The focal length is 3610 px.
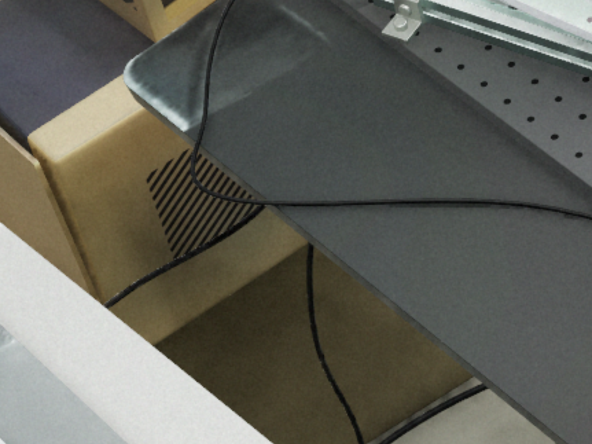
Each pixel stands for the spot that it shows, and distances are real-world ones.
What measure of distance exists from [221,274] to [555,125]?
0.650 metres

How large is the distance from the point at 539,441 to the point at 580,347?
39.47 inches

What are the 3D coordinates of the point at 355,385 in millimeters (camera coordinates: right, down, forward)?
(54, 151, 3328)

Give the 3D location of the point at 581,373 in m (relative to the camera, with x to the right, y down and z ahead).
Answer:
(0.185, 0.098, 2.344)

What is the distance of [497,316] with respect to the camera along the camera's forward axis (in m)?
2.390

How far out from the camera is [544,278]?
240.5 centimetres

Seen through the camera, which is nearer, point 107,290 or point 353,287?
point 107,290

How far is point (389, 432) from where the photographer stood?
339.6cm

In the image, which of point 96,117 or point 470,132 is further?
point 96,117

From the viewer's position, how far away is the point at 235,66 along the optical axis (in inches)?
102.34

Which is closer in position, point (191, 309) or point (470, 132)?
point (470, 132)

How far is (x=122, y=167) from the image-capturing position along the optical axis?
9.597 feet

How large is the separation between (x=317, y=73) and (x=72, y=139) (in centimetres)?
36.8

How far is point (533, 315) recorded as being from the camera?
238.5 cm

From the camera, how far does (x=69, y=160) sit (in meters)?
2.884

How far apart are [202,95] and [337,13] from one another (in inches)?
4.66

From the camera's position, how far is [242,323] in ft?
10.471

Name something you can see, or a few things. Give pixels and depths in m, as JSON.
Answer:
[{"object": "flat grey slab", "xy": [46, 410], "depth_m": 2.509}]
